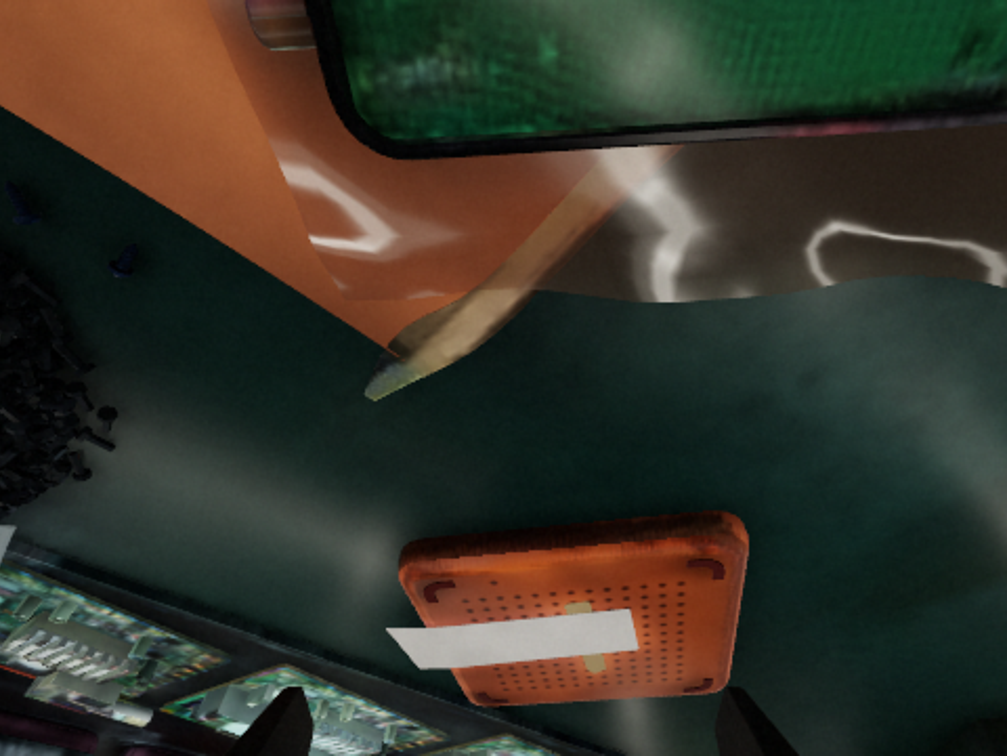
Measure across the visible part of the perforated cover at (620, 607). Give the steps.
Actual span ~ 12.2 cm
Edge pixels: (421, 619), (740, 600)
Span in pixels = sqrt((740 - 421)**2 + (619 - 600)**2) = 320 px
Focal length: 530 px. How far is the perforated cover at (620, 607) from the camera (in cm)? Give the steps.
Depth = focal length * actual span / span in pixels = 530 * 12.2 / 320 = 20.2 cm
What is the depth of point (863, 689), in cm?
27.3
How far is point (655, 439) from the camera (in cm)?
16.2
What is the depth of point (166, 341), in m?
0.14
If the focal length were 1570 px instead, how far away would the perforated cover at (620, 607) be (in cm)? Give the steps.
Depth = focal length * actual span / span in pixels = 1570 * 12.2 / 320 = 59.9 cm
